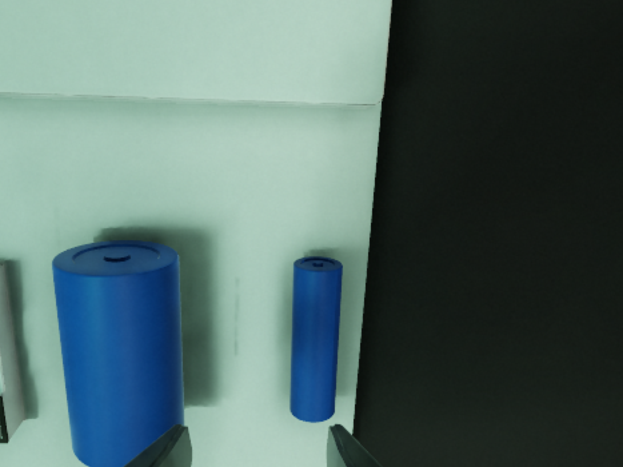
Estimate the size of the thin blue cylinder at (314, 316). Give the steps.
True size ≈ 5.1 cm
Endpoints: (309, 422), (318, 256)
Size in pixels = √((318 − 309)² + (422 − 256)²) = 166 px
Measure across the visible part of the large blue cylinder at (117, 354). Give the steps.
True size ≈ 3.2 cm
Endpoints: (62, 361), (182, 348)
Size in pixels = √((182 − 62)² + (361 − 348)²) = 121 px
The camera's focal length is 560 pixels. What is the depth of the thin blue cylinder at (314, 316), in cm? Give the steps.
Distance = focal length × true size / size in pixels = 560 × 5.1 / 166 = 17.2 cm
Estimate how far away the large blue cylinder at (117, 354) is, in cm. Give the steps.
Distance = focal length × true size / size in pixels = 560 × 3.2 / 121 = 14.8 cm
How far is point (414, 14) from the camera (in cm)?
15.5
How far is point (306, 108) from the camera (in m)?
0.155
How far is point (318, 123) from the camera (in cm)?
15.6
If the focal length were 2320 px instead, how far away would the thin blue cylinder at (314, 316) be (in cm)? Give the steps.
Distance = focal length × true size / size in pixels = 2320 × 5.1 / 166 = 71.3 cm
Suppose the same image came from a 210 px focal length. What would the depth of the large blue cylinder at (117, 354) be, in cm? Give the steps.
Distance = focal length × true size / size in pixels = 210 × 3.2 / 121 = 5.6 cm
